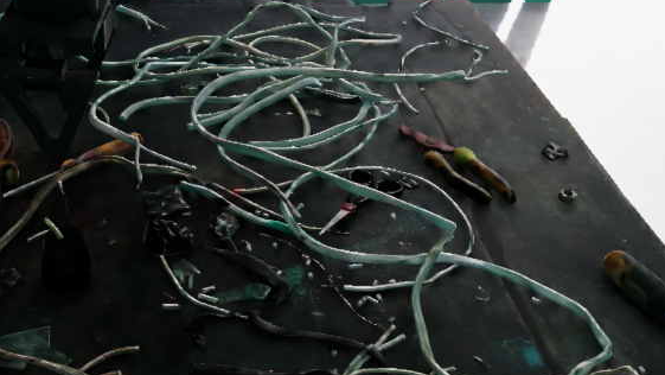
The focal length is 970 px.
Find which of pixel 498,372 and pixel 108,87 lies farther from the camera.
pixel 108,87
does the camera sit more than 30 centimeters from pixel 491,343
yes
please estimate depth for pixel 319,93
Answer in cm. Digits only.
111.3
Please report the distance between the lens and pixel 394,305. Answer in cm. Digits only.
81.4
